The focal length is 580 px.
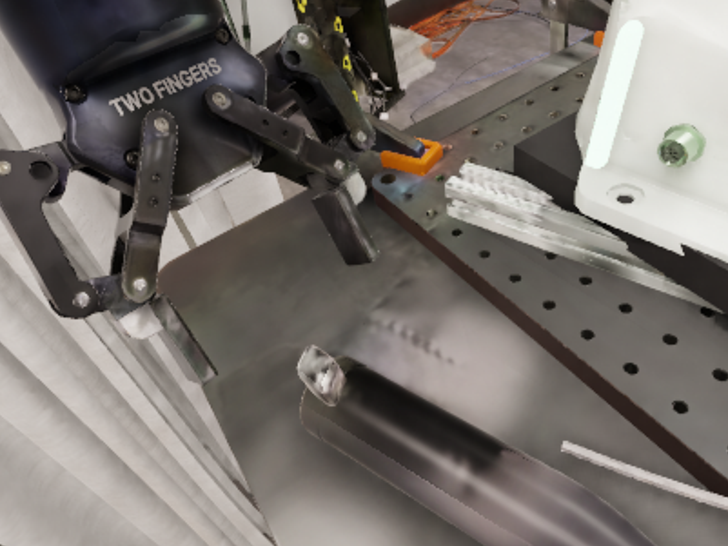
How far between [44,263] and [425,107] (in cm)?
190.8

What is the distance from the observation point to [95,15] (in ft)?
0.590

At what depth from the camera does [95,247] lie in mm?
577

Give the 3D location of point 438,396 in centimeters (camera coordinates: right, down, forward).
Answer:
(3.8, 6.2, 29.1)

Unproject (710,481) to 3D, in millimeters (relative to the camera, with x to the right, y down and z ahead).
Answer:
(139, 84, 232)

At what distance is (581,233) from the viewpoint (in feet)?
0.974

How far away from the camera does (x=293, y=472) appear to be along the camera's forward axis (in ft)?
0.908

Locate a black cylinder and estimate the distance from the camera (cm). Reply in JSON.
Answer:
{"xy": [518, 494], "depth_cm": 21.1}

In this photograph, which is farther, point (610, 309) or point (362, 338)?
point (362, 338)

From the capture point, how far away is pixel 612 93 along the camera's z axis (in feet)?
0.848

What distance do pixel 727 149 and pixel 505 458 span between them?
0.156 meters

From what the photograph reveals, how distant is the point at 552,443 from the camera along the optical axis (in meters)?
0.262

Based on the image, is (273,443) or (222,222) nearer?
(273,443)

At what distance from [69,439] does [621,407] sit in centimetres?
59.0

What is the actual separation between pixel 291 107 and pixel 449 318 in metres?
1.887

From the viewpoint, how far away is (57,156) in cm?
19.6

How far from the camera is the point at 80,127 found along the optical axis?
0.196m

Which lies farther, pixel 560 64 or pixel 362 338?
pixel 560 64
